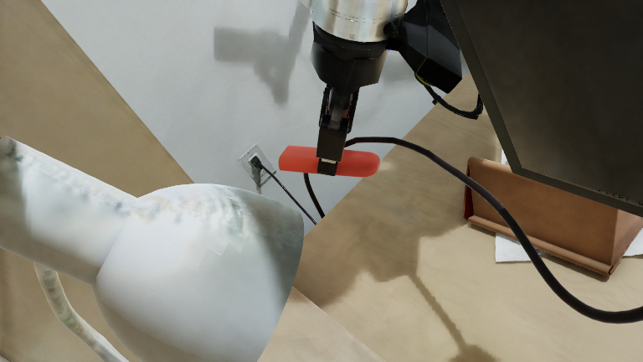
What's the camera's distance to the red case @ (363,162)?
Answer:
24.1 in
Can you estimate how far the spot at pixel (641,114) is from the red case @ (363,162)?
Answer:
15.6 in
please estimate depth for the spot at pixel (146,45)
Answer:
50.4 in
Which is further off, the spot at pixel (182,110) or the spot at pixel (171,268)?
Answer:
The spot at pixel (182,110)
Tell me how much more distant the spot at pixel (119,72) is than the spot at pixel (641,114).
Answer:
40.8 in
